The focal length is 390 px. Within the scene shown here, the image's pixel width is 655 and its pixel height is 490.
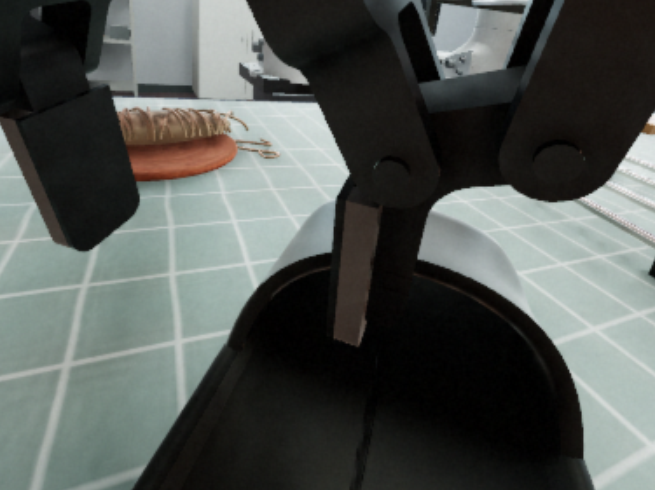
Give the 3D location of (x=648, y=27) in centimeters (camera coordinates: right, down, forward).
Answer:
(2.9, -2.1, 3.2)

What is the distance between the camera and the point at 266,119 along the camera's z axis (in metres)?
0.49

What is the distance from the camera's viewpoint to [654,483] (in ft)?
0.49

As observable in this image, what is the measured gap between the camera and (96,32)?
0.250ft

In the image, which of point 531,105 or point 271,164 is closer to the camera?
point 531,105

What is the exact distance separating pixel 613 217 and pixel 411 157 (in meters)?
0.30

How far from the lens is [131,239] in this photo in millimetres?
228

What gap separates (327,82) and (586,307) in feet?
0.76

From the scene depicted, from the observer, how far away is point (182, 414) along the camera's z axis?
0.11 meters

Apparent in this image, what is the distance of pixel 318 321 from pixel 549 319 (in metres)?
0.13

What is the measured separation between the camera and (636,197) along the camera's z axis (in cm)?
31.8

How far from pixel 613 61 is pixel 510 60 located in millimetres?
22

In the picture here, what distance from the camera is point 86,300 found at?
0.18 metres

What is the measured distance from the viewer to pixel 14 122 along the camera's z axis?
0.239ft

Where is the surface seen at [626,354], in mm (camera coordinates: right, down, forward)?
(139, 44, 197)

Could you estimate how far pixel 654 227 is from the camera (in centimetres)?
32.8

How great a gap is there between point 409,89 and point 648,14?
2.3 centimetres

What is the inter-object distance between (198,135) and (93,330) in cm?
22.0

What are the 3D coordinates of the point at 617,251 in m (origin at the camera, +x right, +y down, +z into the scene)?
(0.206, -0.005, 0.283)
